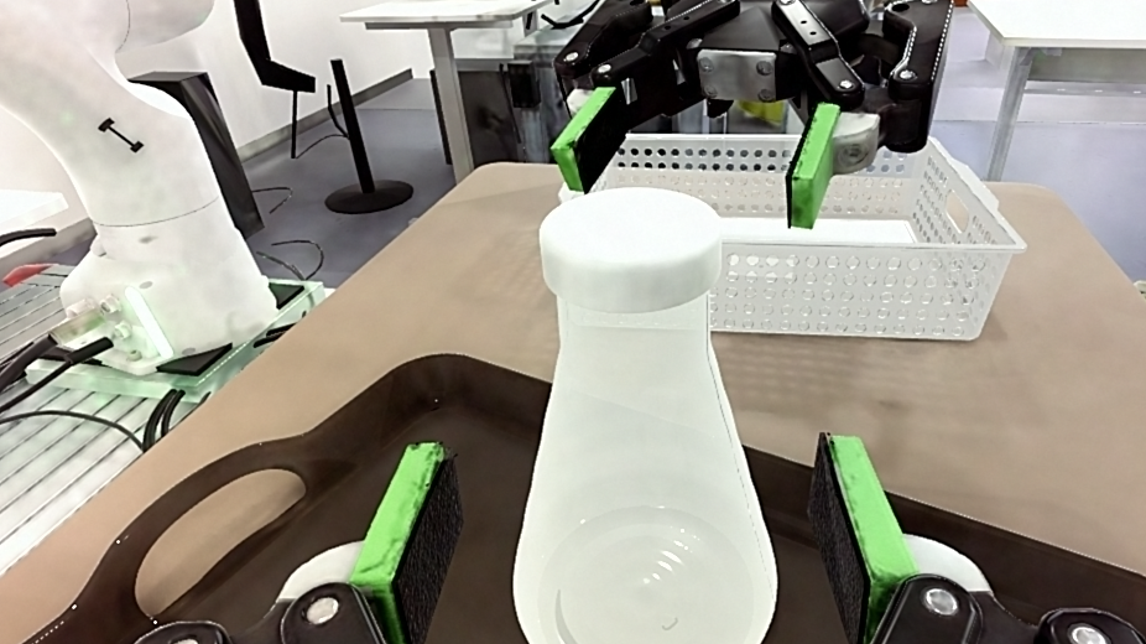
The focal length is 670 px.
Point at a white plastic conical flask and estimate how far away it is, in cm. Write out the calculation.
Location: (663, 623)
Endpoints: (527, 504), (755, 495)
Span in pixels = √((755 − 527)² + (504 − 495)²) = 228 px
Actual span ≈ 8.1 cm
Distance from the camera = focal length × actual span ÷ span in pixels = 670 × 8.1 ÷ 228 = 23.8 cm
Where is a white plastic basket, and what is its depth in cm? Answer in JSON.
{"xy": [764, 269], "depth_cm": 42.1}
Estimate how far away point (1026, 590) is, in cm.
26.9
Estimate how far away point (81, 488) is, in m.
0.562
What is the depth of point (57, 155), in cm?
58.3
